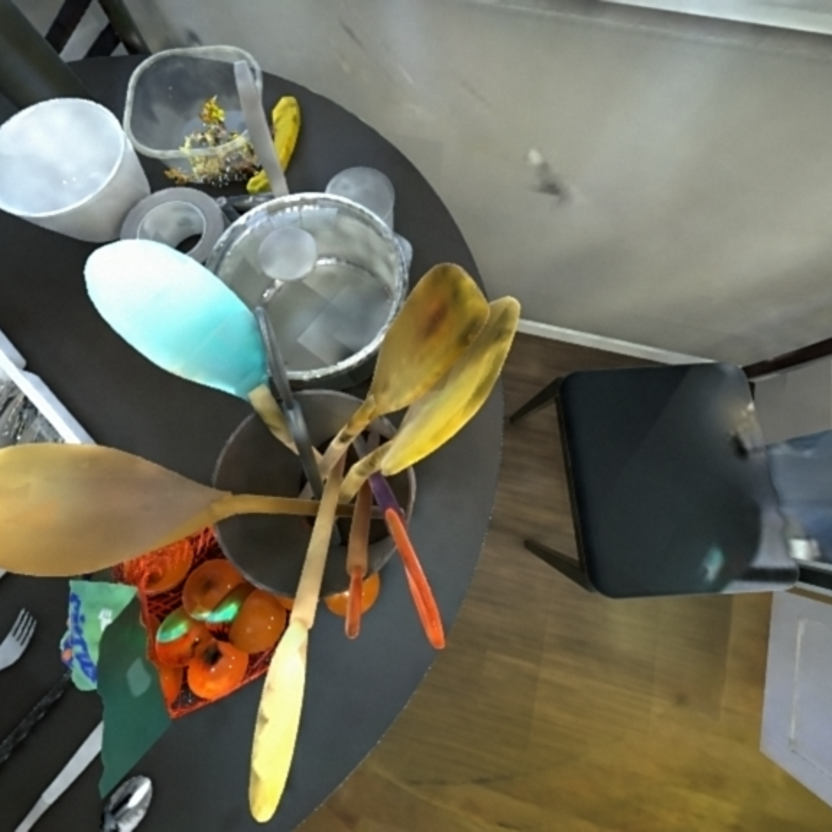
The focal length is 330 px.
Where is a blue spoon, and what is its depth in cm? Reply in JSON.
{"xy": [184, 298], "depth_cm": 14.4}
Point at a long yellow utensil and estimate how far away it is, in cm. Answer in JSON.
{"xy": [288, 682], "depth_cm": 15.0}
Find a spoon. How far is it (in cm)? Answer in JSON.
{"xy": [126, 818], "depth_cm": 30.4}
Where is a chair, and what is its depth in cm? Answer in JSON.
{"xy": [666, 468], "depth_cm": 63.1}
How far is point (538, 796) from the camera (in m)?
0.91
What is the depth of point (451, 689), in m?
0.96
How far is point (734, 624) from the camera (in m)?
0.98
